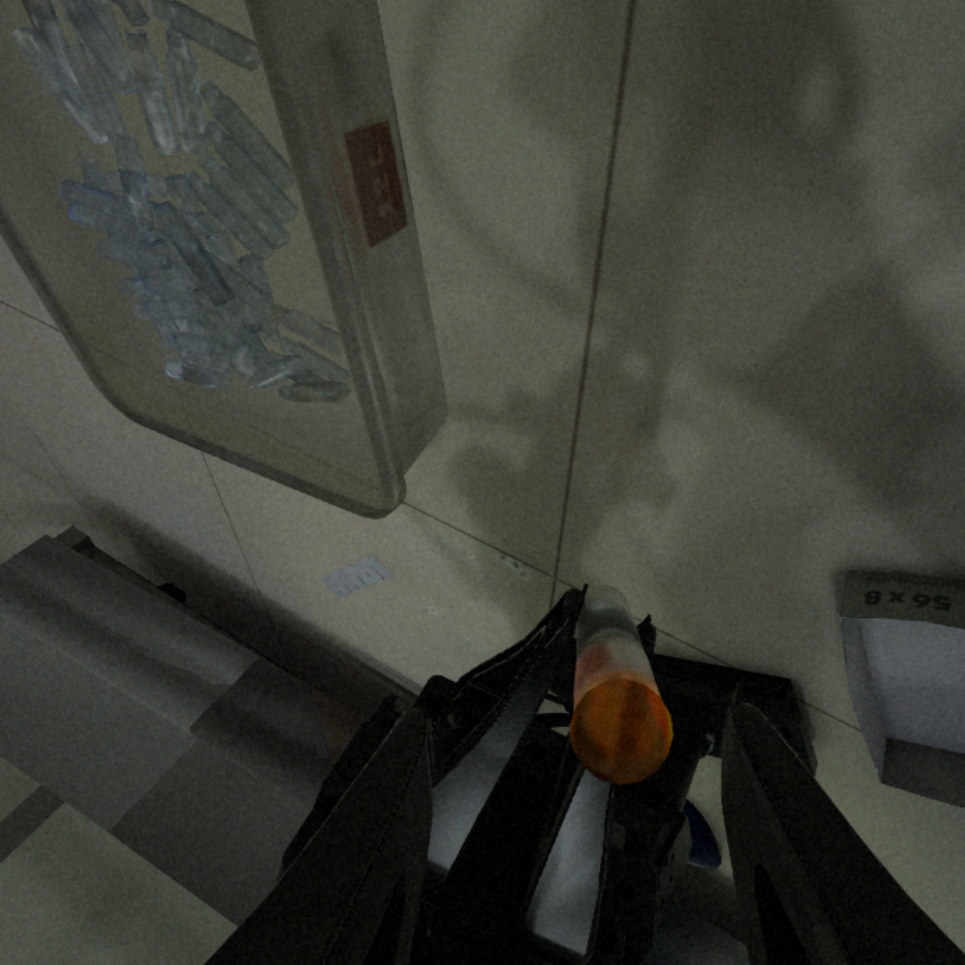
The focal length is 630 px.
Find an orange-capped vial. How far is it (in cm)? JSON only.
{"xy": [628, 713], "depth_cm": 9.7}
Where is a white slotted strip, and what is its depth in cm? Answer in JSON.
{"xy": [350, 577], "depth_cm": 64.7}
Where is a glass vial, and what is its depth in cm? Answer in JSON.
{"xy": [229, 334], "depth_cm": 41.5}
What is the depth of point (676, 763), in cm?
40.9
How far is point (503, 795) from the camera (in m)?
0.194
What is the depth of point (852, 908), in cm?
5.9
